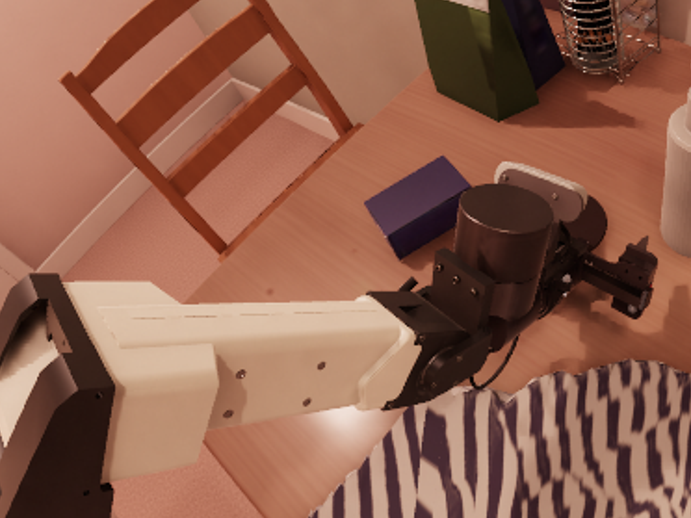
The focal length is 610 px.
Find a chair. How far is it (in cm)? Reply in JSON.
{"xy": [149, 116], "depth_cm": 104.6}
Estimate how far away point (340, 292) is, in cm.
65.9
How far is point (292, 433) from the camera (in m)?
0.59
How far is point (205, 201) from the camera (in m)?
2.06
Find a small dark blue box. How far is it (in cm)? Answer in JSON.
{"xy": [417, 205], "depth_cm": 62.3}
